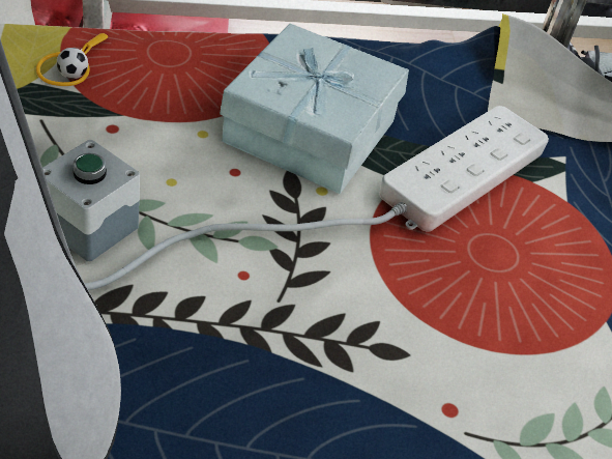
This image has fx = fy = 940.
Need depth of the light blue gift box at (325, 173) from the camera. Tell me briefly.
Somewhere near 973mm.
Quick one: depth of the toy football at (76, 61)? Tell me briefly.
Roughly 1036mm.
need distance the white power strip at (472, 170) to the toy football at (76, 61)
Tell me briefly.
Just about 449mm.
From where this photo was taken, how far away is the spot at (598, 111)? Tell me briefly.
Looks like 1106mm.
Would the gift box lid at (326, 76) be more than 400mm from the camera in this shot?
yep
Please give distance of the light blue gift box at (325, 173) from the power strip cable at (326, 224). Tell me briefly.
Around 70mm.
